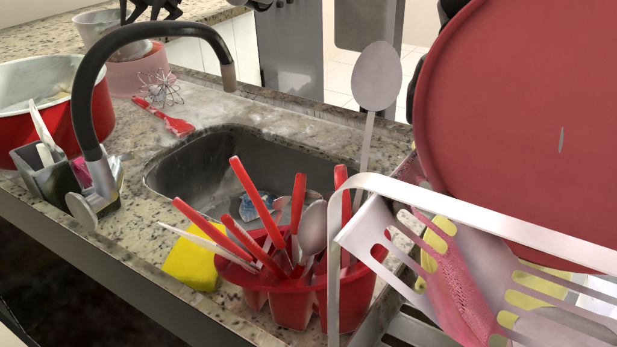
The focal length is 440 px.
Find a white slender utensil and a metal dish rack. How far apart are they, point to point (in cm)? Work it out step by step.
White slender utensil: pixel (221, 249), depth: about 45.4 cm
Metal dish rack: pixel (467, 275), depth: about 36.2 cm
Difference across the image: about 22.3 cm
Depth difference = 45.4 - 36.2 = 9.2 cm
Straight-line distance = sqrt(difference across the image^2 + depth difference^2) = sqrt(22.3^2 + 9.2^2) = 24.1 cm
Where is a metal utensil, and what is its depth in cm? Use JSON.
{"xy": [374, 81], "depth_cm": 43.9}
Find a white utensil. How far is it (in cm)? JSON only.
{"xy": [41, 132], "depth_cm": 60.6}
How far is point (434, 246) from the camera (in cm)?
52.1
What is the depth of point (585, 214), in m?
0.35
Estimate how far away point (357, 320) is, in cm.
52.3
